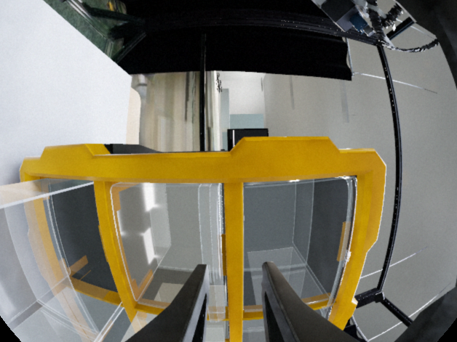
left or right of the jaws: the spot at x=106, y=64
Left

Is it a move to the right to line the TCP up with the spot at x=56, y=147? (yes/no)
No

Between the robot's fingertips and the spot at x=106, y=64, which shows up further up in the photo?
The spot at x=106, y=64

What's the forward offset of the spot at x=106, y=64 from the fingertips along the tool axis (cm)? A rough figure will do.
24cm

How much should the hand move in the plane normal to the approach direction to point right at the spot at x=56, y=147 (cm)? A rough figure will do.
Left 13cm, then up 5cm

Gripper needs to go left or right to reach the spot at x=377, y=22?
Right

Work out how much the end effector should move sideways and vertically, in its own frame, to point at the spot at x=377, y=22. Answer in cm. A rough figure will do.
Right 12cm, then up 15cm

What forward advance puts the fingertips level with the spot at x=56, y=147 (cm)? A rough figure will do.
4cm

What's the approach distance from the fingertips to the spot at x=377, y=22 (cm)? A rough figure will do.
7cm

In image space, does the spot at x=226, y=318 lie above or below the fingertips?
Below

